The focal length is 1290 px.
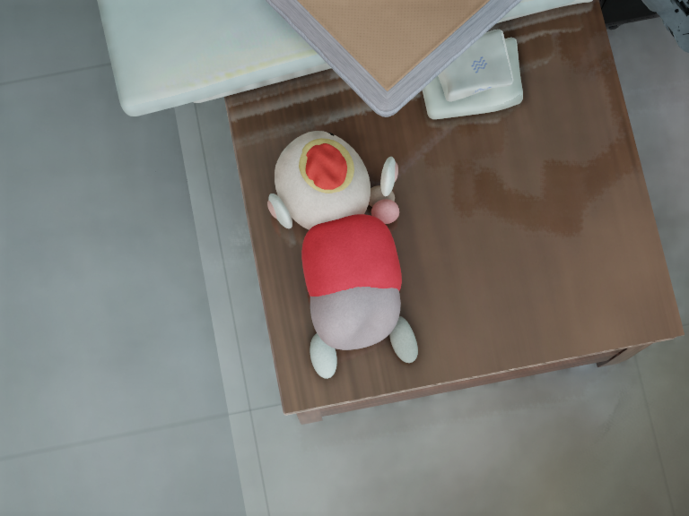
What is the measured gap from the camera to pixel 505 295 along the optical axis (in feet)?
7.263

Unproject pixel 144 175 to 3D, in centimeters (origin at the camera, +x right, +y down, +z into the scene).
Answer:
(-42.6, -17.7, 274.8)

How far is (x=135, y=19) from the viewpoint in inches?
83.90

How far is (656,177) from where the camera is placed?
2743mm

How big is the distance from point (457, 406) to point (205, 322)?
0.548 meters

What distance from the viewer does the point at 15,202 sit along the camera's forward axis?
8.976ft

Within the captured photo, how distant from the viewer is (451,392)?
264.6 cm

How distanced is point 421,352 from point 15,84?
116.7 cm

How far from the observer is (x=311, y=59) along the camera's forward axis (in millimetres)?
2122

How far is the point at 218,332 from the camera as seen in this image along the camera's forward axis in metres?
2.675

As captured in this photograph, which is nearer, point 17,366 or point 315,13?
point 315,13

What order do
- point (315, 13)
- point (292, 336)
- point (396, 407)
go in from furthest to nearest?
point (396, 407) → point (292, 336) → point (315, 13)

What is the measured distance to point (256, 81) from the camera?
7.021ft

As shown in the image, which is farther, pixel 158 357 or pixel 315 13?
pixel 158 357

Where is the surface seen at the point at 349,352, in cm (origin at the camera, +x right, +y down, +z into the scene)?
(0.8, 16.1, 219.3)

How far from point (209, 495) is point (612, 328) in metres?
0.909

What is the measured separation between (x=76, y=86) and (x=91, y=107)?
5.9 cm

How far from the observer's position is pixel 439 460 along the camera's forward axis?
2.617m

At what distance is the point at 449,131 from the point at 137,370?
2.800 feet

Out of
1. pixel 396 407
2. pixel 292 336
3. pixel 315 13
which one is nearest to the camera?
pixel 315 13

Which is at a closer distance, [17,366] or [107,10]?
[107,10]

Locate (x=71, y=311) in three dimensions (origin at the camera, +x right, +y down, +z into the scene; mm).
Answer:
(-570, 111, 2685)

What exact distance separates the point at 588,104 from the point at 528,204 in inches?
8.47
